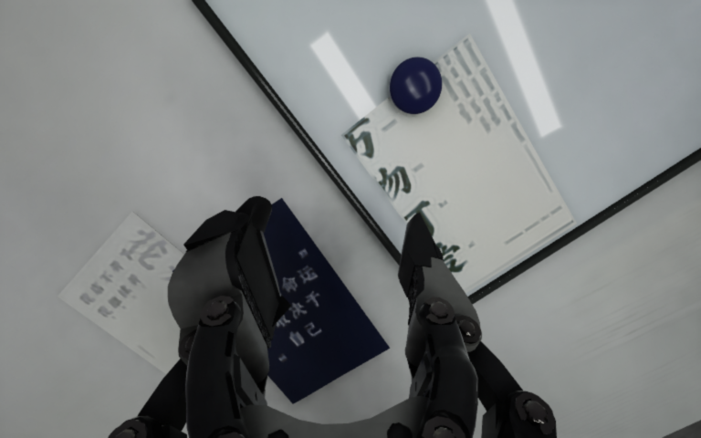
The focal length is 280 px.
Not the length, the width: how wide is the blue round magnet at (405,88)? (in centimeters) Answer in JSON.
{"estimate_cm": 3.0}
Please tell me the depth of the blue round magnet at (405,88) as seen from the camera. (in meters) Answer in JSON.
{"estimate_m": 0.159}
